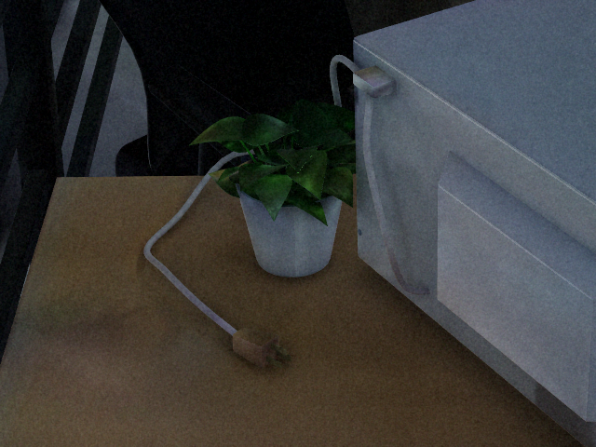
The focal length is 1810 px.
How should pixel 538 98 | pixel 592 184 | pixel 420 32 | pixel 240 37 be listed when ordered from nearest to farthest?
1. pixel 592 184
2. pixel 538 98
3. pixel 420 32
4. pixel 240 37

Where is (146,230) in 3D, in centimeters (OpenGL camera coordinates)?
(-16.0, -0.7, -191.5)

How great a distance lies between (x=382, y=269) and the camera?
1789mm

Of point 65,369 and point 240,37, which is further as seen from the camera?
point 240,37

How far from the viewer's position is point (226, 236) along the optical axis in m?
1.901

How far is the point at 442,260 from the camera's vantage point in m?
1.619

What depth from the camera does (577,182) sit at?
1.458 metres

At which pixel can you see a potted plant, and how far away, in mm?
(295, 238), 1793 mm

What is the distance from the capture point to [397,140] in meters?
1.683

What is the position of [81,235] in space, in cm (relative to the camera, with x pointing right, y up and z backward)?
(-22.9, -1.2, -191.1)

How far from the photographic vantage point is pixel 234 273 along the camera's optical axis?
72.47 inches

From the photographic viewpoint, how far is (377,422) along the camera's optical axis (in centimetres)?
162.8

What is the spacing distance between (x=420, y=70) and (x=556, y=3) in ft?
0.627

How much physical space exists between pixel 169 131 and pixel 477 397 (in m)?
0.999

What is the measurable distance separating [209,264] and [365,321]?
19.0 centimetres

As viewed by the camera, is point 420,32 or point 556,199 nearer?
point 556,199

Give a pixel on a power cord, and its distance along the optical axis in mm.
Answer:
(263,346), 1686 mm

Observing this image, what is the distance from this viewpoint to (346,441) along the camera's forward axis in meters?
1.606

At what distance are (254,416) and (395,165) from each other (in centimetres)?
27.2
